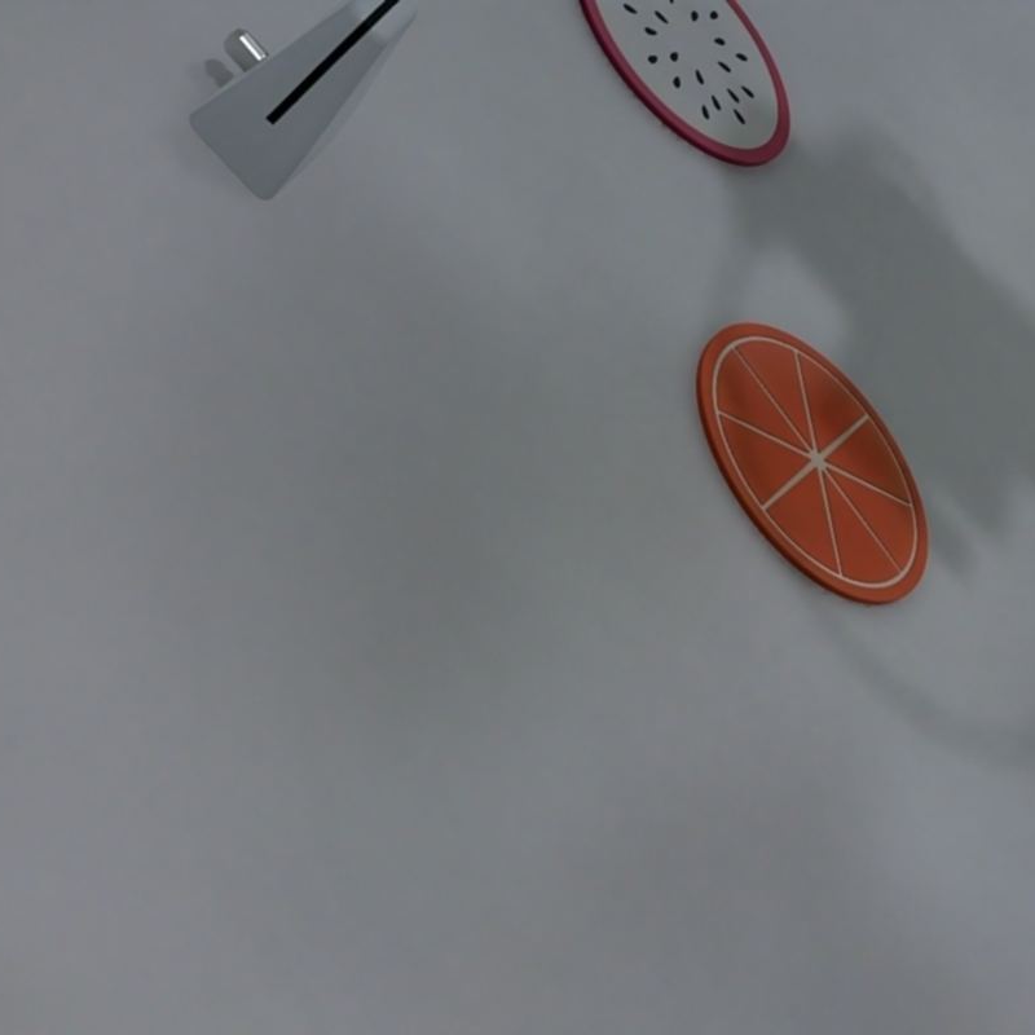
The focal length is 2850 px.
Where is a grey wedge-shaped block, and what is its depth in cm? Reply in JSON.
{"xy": [256, 130], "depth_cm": 73.6}
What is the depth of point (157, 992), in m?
0.581
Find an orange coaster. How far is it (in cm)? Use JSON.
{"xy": [862, 505], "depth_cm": 88.2}
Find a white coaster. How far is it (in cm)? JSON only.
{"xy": [688, 40], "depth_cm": 95.8}
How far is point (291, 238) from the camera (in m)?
0.745
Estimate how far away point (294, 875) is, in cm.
62.7
